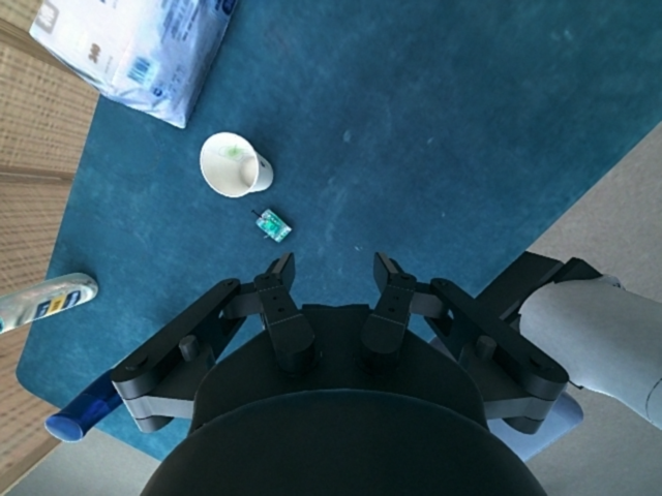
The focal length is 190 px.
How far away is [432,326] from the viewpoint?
10.4 cm

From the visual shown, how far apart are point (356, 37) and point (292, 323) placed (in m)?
0.370

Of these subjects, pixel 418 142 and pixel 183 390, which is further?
pixel 418 142

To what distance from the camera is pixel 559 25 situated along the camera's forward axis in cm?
24.6

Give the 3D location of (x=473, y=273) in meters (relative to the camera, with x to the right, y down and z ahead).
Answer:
(0.244, 0.043, 0.332)

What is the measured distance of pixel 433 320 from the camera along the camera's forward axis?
0.105m

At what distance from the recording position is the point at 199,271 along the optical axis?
0.363 m

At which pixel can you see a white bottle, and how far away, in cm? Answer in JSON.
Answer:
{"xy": [86, 287], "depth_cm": 36.5}

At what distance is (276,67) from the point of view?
27.6 centimetres

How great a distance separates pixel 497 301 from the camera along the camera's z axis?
0.372m

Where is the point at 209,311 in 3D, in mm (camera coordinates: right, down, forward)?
(-52, 27, 83)

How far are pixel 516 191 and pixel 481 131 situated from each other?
10.7cm

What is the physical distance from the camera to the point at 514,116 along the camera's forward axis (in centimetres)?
27.3

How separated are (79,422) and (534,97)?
2.388ft

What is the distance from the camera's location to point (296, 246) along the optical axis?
1.114 feet

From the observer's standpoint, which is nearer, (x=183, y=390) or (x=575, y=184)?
(x=183, y=390)

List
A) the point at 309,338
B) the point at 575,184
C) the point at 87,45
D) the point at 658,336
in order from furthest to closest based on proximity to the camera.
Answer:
1. the point at 575,184
2. the point at 658,336
3. the point at 87,45
4. the point at 309,338

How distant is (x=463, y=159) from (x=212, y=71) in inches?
15.43
